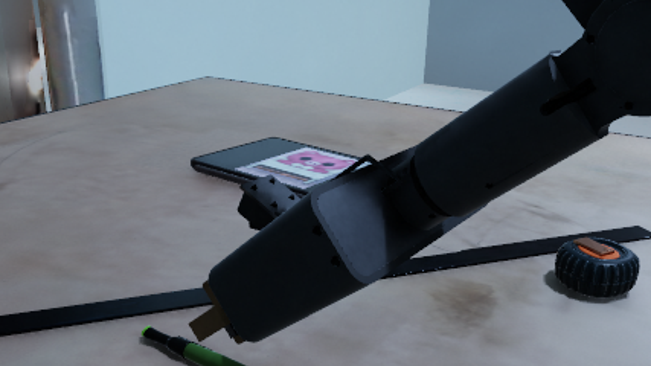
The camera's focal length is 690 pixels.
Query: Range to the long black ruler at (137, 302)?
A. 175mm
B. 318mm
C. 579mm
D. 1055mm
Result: C
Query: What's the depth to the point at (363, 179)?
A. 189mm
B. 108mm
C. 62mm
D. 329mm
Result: D
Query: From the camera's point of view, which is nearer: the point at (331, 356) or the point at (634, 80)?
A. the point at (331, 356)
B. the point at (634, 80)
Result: B
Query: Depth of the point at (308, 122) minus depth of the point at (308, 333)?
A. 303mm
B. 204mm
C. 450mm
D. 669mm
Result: D
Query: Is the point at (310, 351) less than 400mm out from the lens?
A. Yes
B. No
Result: B
